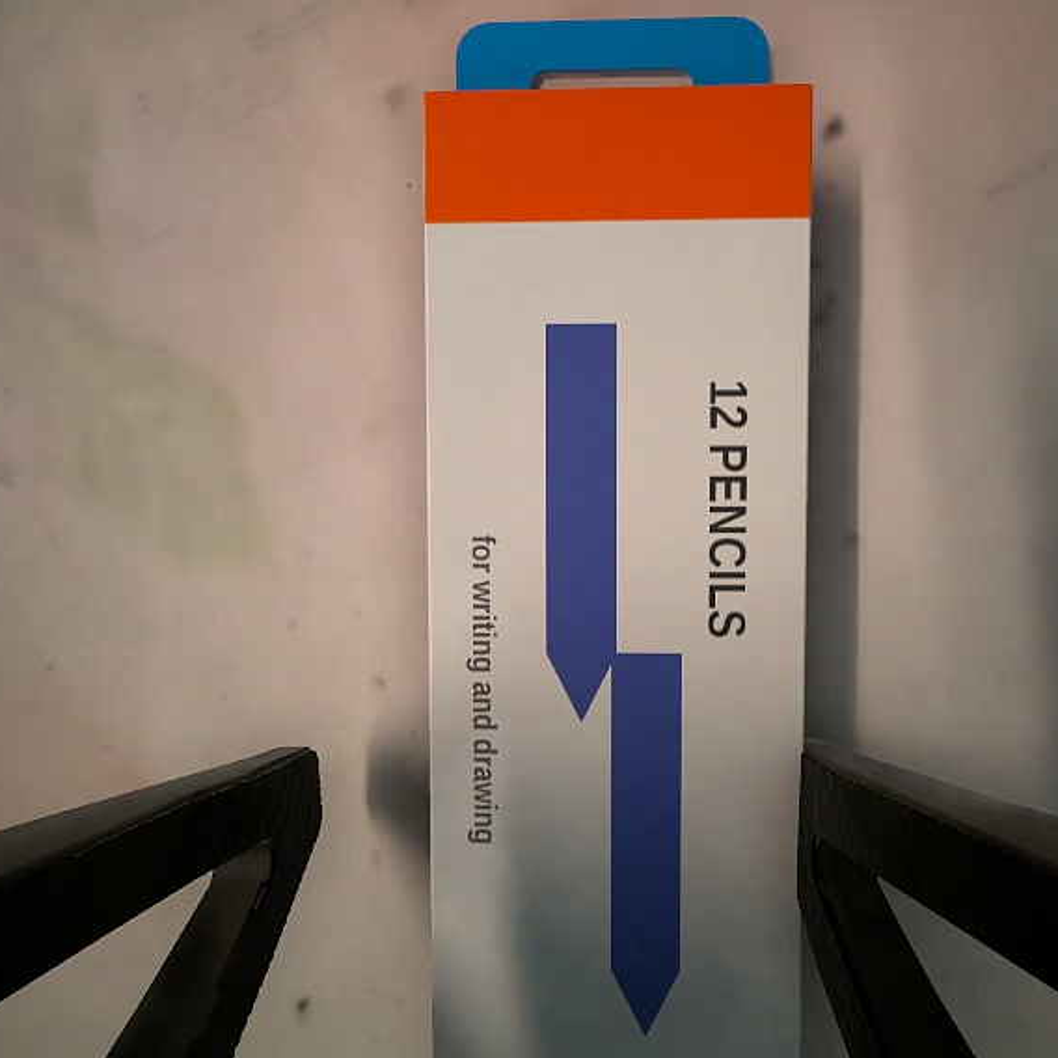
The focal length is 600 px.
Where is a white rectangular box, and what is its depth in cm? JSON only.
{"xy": [602, 857], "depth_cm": 7.7}
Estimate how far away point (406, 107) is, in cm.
9.0
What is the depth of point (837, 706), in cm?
9.2
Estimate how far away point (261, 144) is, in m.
0.091
